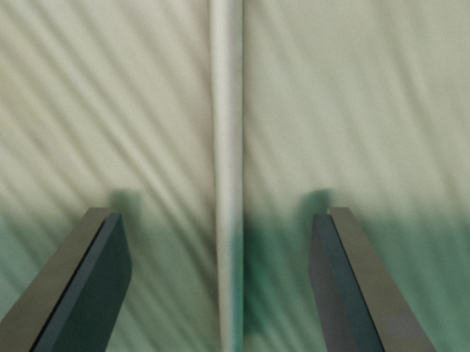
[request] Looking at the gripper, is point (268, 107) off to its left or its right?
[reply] To grasp point (268, 107), the jaws have to slide right.
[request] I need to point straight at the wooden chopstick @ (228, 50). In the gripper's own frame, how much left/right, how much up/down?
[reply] To line the gripper up with the wooden chopstick @ (228, 50) in its own frame, it should move 0.2 cm to the right and 3.6 cm up.
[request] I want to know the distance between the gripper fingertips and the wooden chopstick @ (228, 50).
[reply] From the fingertips, the distance to the wooden chopstick @ (228, 50) comes to 3.7 cm.
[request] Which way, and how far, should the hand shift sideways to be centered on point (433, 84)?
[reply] I need to move sideways to line up with point (433, 84), and the move is 4.3 cm to the right.
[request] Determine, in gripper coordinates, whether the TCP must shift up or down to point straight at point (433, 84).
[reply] To aim directly at point (433, 84), the end effector must shift, in its own frame, up.
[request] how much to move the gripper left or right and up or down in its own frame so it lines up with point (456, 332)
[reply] To line the gripper up with point (456, 332) in its own frame, it should move 6.5 cm to the right and 4.2 cm down.
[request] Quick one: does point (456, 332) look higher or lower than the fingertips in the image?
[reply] Point (456, 332) is lower in the image.
